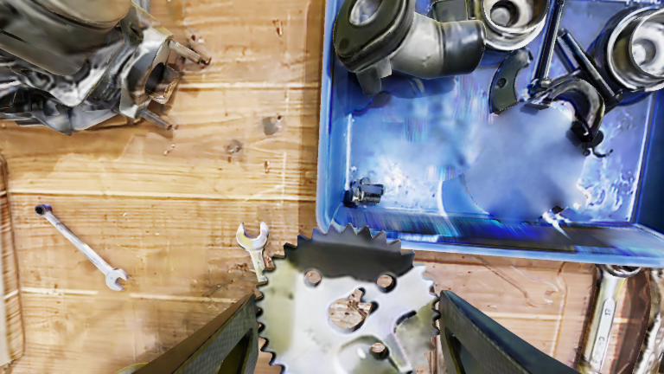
> The long bolt at (585, 65): lateral and vertical shift needed to align the TCP?
18.2 cm right, 10.5 cm up
> Please report the distance between the lens and the curved metal fork at (593, 105).
17.0 cm
> gripper-frame offset to the dark metal bracket at (512, 65)?
13.1 cm right, 10.6 cm up, 13.4 cm forward
> how much do i slide the jaws over and up or down so they're lined up on the curved metal fork at (593, 105)
18.7 cm right, 7.6 cm up
> what's the side-to-side gap from the fingers to the intake elbow at (407, 33)
3.5 cm right
> What is the forward (approach-axis) distance from the jaw tips to the intake elbow at (407, 33)?
8.2 cm
> The small combination wrench at (112, 275) is to the right of the end effector, true? Reply YES or NO.
NO
